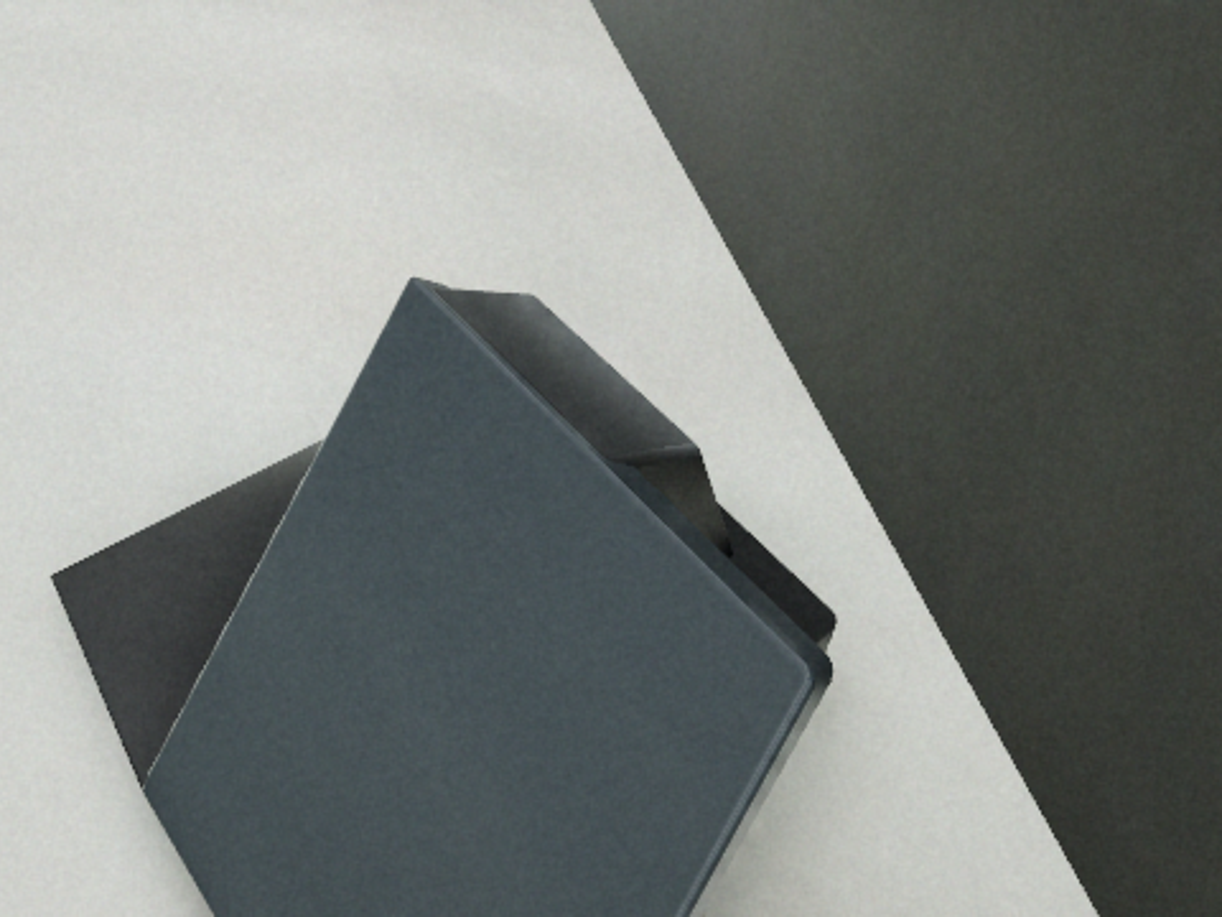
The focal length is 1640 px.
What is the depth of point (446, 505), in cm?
13.7
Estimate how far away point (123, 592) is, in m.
0.17
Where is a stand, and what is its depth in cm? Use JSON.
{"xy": [556, 686], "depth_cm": 12.5}
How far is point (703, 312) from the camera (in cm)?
25.2
